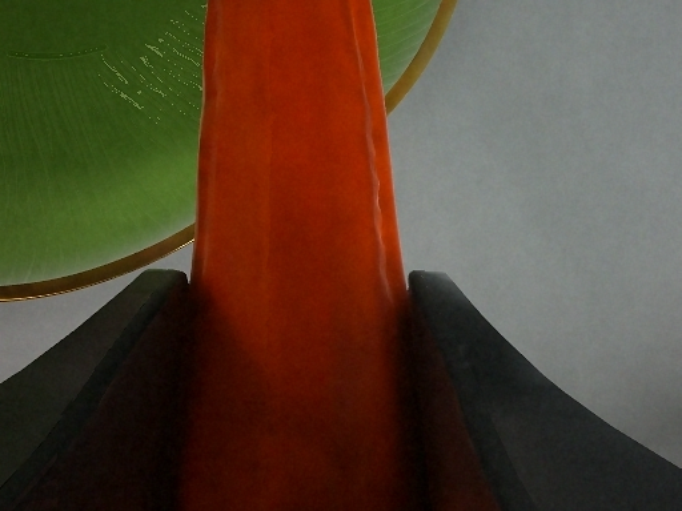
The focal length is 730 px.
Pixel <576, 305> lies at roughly 19.9 cm from the camera.
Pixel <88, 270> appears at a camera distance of 15.7 cm.
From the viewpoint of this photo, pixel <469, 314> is 9.1 cm away.
